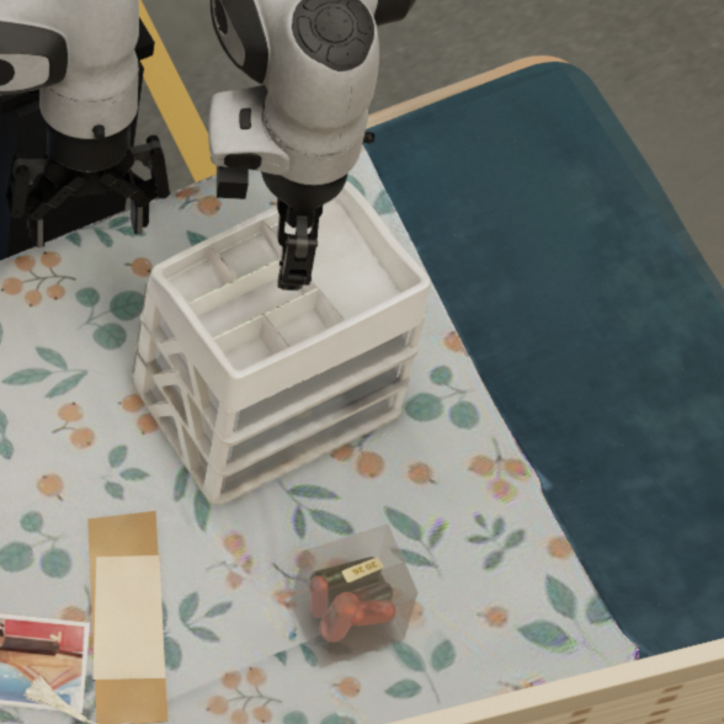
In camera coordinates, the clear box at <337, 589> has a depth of 3.72 m.
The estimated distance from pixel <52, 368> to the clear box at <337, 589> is 0.40 m.
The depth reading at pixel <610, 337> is 4.02 m.
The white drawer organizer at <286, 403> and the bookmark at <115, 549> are 0.22 m apart.
